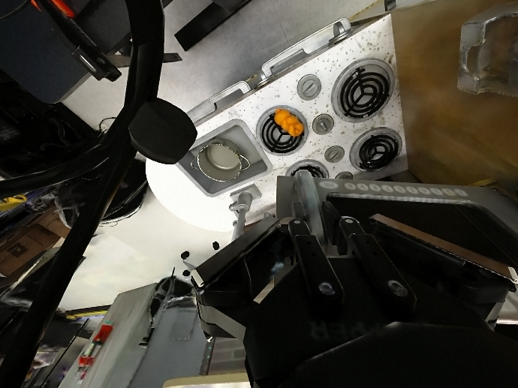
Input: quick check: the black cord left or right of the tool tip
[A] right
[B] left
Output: [B]
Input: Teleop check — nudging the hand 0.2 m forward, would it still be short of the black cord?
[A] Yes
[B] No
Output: [B]
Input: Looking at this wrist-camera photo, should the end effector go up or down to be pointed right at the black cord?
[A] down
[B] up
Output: [B]
